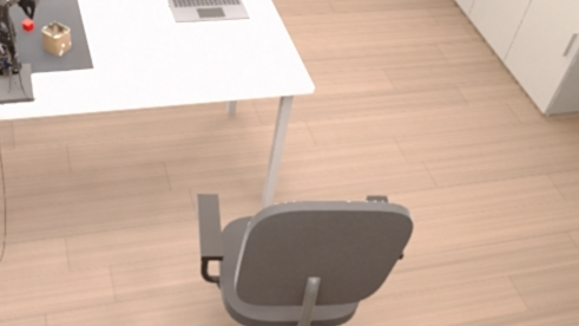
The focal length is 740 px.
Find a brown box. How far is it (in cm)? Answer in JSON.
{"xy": [54, 44], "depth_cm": 269.0}
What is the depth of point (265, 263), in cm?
207.6
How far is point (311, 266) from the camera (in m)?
2.112
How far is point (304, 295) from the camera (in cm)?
221.5
